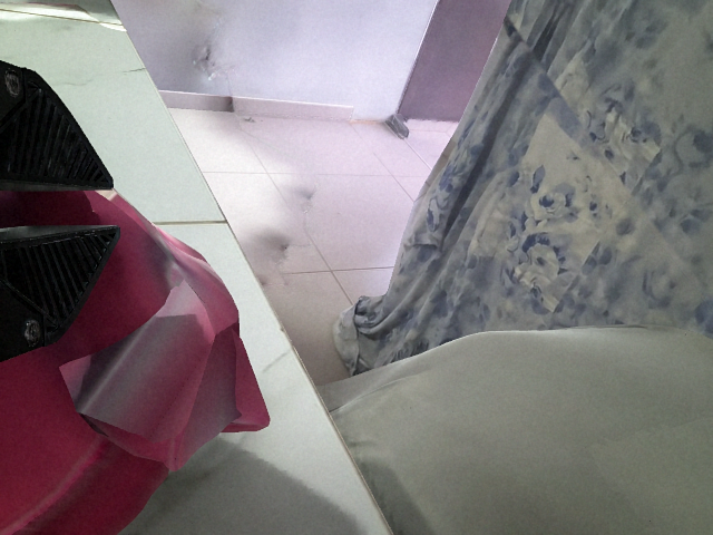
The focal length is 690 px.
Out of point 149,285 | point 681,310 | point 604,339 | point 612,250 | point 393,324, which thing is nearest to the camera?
point 149,285

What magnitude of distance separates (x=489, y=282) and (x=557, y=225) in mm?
243

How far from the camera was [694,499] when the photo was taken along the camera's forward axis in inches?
20.43

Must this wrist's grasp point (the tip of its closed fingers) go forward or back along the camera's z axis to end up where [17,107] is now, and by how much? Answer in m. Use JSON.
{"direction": "back", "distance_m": 0.046}

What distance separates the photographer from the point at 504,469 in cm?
50.7

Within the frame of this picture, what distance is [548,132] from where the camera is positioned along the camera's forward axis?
1477 mm

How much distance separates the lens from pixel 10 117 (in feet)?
0.463

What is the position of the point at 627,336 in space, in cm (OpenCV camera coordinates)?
(32.9, 8.3, 83.2)

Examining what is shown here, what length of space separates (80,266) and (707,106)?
1.251m

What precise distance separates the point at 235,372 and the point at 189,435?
3.5 centimetres

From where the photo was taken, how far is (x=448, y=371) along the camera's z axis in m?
0.617

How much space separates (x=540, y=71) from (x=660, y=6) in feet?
0.949

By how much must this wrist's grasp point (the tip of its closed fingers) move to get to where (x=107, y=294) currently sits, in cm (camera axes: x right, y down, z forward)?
(0.7, 2.5, 1.1)

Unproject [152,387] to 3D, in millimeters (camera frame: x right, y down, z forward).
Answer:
(-56, 33, 188)

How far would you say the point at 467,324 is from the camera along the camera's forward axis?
170.7 cm

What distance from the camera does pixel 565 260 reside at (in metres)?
1.459

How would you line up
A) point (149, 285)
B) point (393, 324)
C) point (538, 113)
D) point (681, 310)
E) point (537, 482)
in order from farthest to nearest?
point (393, 324) → point (538, 113) → point (681, 310) → point (537, 482) → point (149, 285)

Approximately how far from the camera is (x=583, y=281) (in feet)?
4.687

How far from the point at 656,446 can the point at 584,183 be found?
3.091ft

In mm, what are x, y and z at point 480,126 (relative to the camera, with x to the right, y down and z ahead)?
(300, -341, 1657)

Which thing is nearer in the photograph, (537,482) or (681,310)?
(537,482)

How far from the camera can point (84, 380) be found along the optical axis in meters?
0.195

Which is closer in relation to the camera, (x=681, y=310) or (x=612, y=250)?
(x=681, y=310)

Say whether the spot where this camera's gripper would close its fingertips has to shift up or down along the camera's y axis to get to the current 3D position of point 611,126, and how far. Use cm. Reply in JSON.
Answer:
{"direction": "up", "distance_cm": 26.0}

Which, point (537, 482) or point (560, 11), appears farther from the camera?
point (560, 11)

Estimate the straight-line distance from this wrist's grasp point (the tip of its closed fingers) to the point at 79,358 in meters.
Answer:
0.045

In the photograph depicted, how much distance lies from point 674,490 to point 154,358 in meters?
0.464
